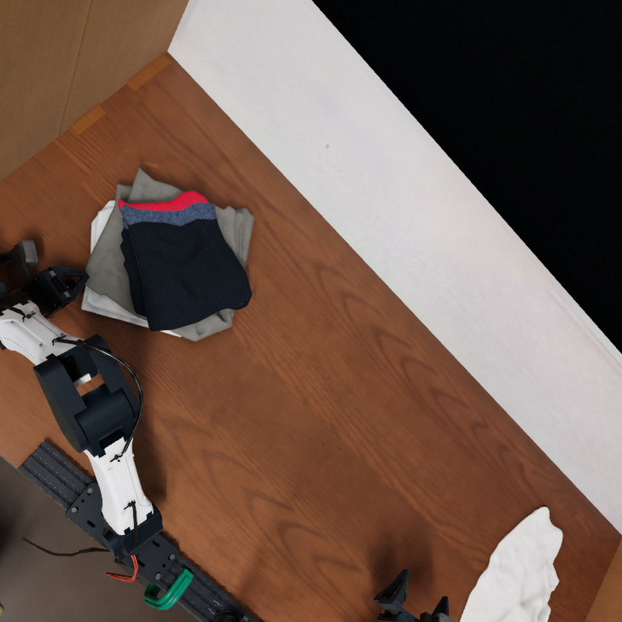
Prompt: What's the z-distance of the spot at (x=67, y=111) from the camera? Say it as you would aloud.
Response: one hundred twenty-four centimetres

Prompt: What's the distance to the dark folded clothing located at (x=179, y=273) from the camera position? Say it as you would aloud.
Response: one hundred twenty-five centimetres

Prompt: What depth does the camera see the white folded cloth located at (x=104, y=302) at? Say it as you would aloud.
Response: one hundred twenty-six centimetres

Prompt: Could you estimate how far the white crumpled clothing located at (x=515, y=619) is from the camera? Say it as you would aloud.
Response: one hundred fifty-three centimetres

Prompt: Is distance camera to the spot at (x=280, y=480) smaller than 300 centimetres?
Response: yes

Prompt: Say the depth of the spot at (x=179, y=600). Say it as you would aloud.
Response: one hundred nineteen centimetres

